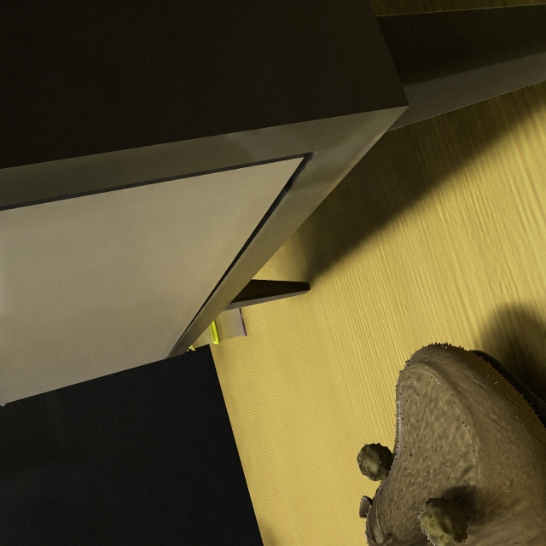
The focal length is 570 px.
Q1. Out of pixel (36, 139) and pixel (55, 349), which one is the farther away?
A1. Pixel (55, 349), by depth.

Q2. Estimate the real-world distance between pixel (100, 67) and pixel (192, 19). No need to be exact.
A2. Around 2 centimeters, point to point.

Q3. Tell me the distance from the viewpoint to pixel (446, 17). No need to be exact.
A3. Somewhere near 17 centimeters.

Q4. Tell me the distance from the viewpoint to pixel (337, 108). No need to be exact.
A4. Roughly 11 centimeters from the viewpoint.

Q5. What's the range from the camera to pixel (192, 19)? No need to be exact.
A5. It's 11 centimeters away.

